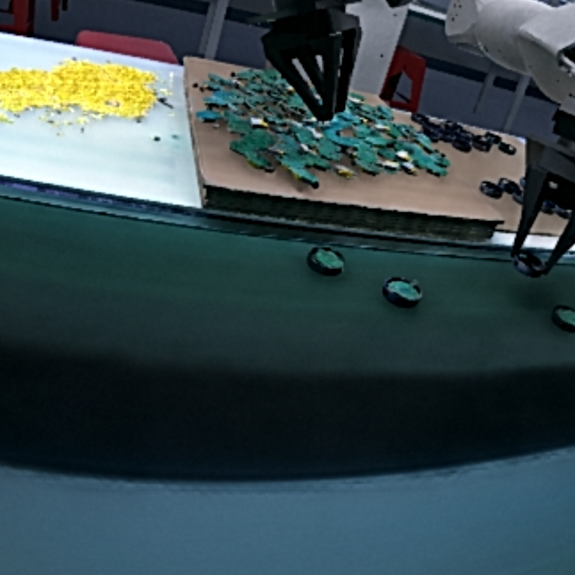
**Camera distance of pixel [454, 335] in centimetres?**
41.3

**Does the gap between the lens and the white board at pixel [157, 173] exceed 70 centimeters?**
no

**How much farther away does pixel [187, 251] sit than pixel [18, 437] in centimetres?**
16.4

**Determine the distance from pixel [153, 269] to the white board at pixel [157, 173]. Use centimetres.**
12.7

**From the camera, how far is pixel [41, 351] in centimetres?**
29.5

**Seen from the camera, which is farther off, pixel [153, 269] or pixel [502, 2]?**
pixel [502, 2]

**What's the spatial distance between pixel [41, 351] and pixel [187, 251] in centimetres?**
14.8

